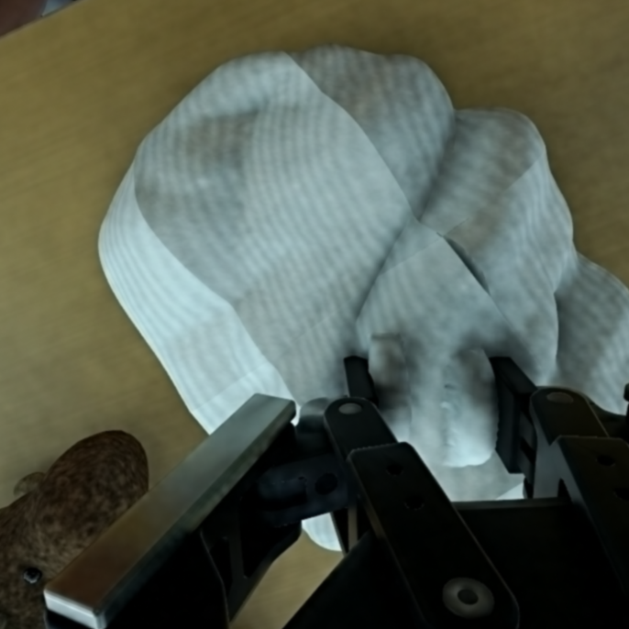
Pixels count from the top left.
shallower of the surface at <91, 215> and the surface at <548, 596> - The surface at <548, 596>
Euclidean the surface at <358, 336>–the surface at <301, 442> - 0.04 m
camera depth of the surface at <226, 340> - 0.16 m
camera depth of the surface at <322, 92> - 0.14 m
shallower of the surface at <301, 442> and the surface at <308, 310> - The surface at <301, 442>
